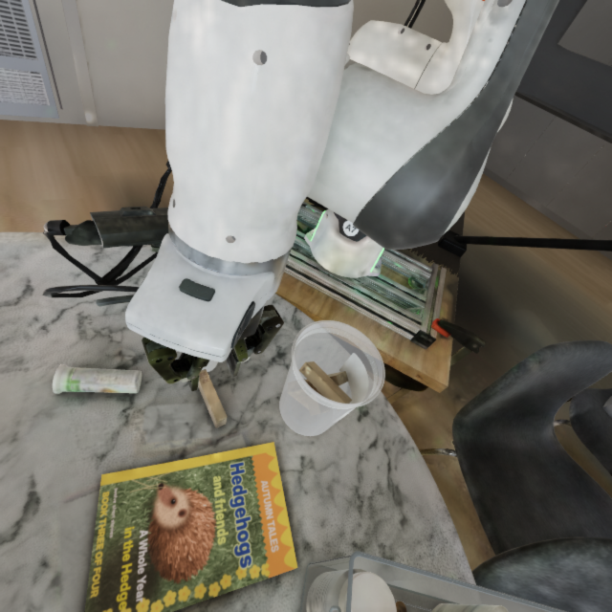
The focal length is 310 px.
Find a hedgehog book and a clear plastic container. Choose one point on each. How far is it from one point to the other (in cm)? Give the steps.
Hedgehog book: pixel (169, 545), depth ~ 31.4 cm
Clear plastic container: pixel (311, 415), depth ~ 37.6 cm
Difference across the image ~ 18.0 cm
Depth difference = 37.6 - 31.4 = 6.2 cm
Straight-line distance = sqrt(difference across the image**2 + depth difference**2) = sqrt(18.0**2 + 6.2**2) = 19.0 cm
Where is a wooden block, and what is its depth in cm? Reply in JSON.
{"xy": [219, 420], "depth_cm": 39.1}
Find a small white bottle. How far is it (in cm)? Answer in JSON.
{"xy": [111, 380], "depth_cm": 38.3}
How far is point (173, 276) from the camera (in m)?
0.192
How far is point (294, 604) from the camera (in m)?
0.318
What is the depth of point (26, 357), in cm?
39.9
